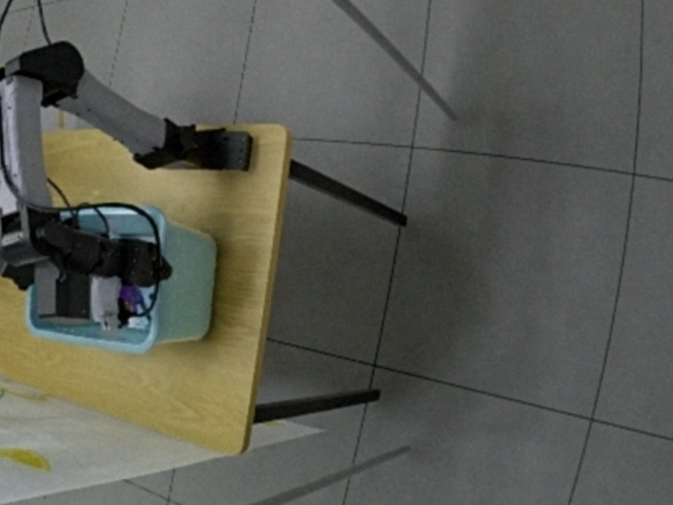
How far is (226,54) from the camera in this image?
2154mm

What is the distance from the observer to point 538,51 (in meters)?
1.72

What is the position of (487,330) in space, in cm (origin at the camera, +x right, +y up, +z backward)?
(38.9, -19.2, -169.9)

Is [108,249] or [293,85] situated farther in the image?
[293,85]

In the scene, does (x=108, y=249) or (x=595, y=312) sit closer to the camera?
(x=108, y=249)

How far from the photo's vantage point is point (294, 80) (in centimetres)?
202.9

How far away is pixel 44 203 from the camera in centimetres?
79.1

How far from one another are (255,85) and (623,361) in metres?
1.34

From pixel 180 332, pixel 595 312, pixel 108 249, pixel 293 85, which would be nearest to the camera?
pixel 108 249

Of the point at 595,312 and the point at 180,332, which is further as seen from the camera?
the point at 595,312

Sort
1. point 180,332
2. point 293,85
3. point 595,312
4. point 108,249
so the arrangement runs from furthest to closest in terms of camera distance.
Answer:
1. point 293,85
2. point 595,312
3. point 180,332
4. point 108,249

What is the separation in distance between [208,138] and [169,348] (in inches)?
15.40

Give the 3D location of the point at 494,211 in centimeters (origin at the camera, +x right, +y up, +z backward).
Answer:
(41.0, 10.9, -172.8)

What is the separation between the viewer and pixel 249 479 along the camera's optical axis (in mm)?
1936

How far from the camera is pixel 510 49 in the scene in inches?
68.93

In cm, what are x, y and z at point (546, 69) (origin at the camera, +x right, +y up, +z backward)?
(56.5, 48.2, -170.4)

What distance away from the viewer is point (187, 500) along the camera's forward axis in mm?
2022

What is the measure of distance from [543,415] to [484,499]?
26.2 centimetres

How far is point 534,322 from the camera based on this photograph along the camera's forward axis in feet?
5.41

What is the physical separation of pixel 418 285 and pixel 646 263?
59.8 cm

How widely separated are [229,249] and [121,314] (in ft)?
0.95

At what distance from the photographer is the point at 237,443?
3.670 feet

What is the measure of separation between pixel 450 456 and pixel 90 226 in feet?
3.51
